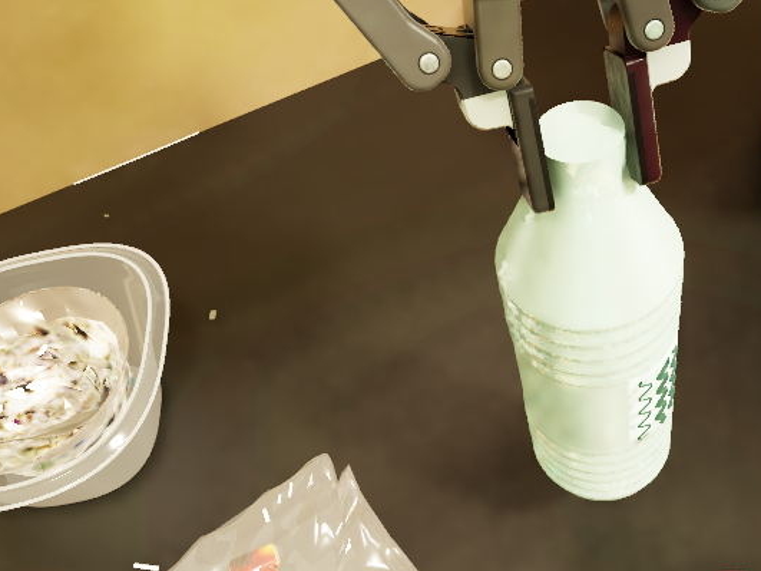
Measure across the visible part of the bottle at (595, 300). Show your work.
True span ≈ 6.0 cm
Opposite edges: (503, 300), (680, 300)
Span in the image = 680 − 503 = 177 px
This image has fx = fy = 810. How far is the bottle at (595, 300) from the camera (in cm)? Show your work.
Depth = focal length × true span ÷ span in the image = 810 × 6.0 ÷ 177 = 27.5 cm
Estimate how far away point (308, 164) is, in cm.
63.3
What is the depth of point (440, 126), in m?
0.638
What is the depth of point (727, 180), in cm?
56.2
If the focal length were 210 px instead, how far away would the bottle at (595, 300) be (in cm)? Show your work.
Depth = focal length × true span ÷ span in the image = 210 × 6.0 ÷ 177 = 7.1 cm
